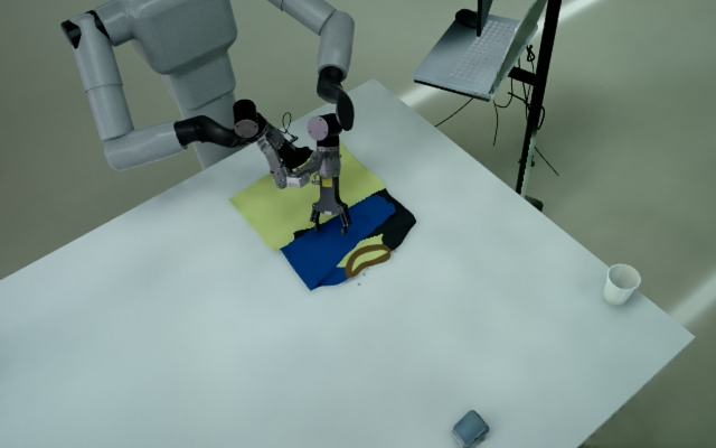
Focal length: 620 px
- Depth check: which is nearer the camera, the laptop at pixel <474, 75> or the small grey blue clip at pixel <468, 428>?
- The small grey blue clip
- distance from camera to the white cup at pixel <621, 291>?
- 1.40 meters
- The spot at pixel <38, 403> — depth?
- 1.41 meters
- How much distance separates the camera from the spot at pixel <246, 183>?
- 1.77 meters
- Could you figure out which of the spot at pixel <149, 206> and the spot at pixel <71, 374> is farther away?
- The spot at pixel <149, 206>
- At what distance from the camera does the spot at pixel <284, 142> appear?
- 1.59 meters
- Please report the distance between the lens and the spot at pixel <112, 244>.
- 1.67 meters
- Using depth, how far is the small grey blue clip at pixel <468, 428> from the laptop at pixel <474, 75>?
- 0.99 meters
